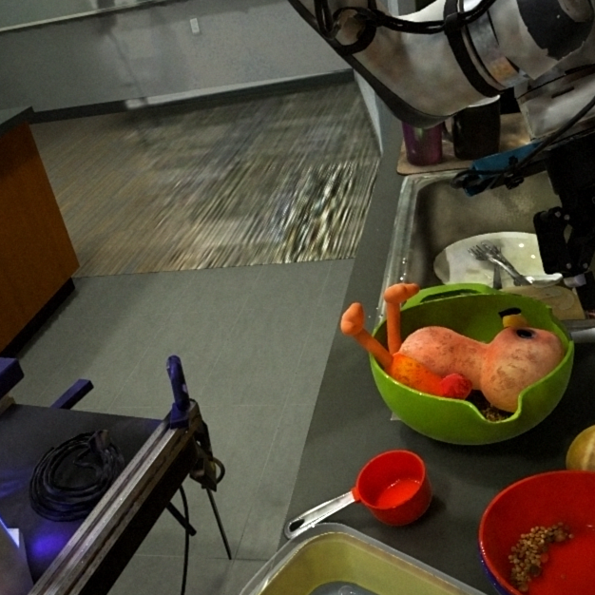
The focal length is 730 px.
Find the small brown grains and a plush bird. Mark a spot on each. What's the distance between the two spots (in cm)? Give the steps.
Small brown grains: pixel (537, 571), depth ≈ 54.7 cm
Plush bird: pixel (502, 383), depth ≈ 67.2 cm
Difference across the image ≈ 13.4 cm
Depth difference = 67.2 - 54.7 = 12.5 cm
Total distance = √(difference across the image² + depth difference²) = √(13.4² + 12.5²) = 18.3 cm
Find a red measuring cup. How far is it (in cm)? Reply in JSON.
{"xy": [402, 485], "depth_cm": 65.6}
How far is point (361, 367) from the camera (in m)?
0.843
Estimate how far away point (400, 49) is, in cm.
64.5
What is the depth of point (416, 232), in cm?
113.6
